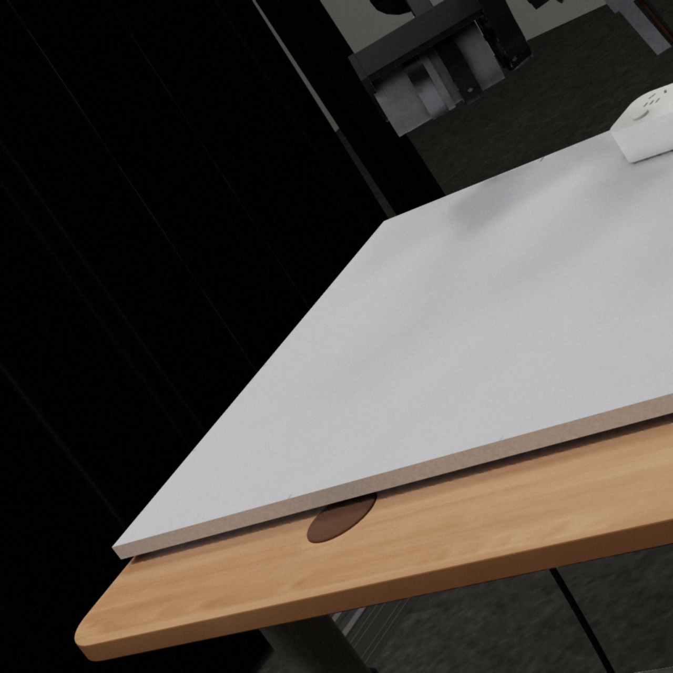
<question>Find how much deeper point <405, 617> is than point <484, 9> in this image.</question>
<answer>95 centimetres</answer>
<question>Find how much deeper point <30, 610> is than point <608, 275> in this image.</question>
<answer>109 centimetres</answer>
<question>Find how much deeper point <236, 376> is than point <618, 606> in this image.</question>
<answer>48 centimetres</answer>
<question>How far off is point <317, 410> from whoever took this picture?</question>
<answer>142 centimetres</answer>
